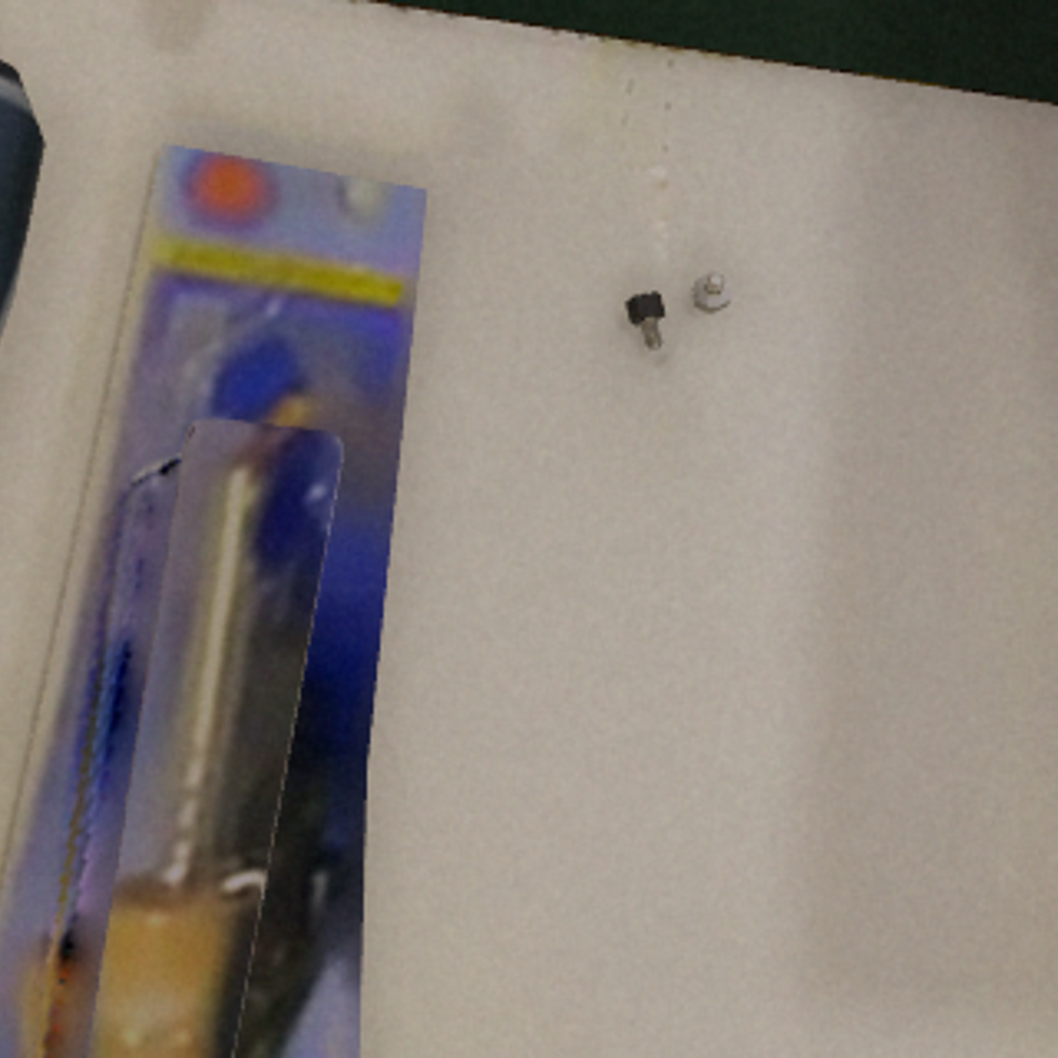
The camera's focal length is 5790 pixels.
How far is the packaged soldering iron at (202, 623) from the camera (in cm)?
110.0
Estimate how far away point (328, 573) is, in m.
1.10
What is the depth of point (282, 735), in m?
1.08
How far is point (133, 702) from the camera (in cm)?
109.4
